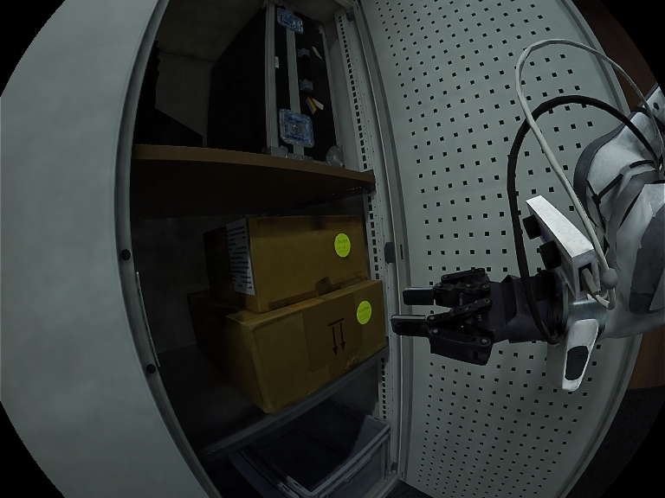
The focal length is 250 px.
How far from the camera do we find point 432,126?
0.523 meters

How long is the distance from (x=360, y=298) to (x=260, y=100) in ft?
1.916

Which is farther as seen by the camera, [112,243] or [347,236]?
[347,236]

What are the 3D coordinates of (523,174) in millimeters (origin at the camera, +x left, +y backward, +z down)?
(-372, -378, -146)

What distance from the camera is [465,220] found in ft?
1.632

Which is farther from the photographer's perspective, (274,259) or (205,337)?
(205,337)

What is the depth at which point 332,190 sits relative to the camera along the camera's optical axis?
0.738 m

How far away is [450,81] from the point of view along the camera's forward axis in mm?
455

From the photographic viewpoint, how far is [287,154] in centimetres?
57.4

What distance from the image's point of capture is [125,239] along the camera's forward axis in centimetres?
23.5

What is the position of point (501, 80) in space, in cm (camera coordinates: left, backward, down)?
(-35.6, -36.1, -35.4)

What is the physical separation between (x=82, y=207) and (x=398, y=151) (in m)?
0.663

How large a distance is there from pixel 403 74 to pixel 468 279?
0.582 m

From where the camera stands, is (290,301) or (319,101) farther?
(319,101)

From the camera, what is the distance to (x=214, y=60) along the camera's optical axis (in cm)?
87.5

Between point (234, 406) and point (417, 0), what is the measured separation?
1152 millimetres

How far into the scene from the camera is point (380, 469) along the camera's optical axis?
70.3 cm
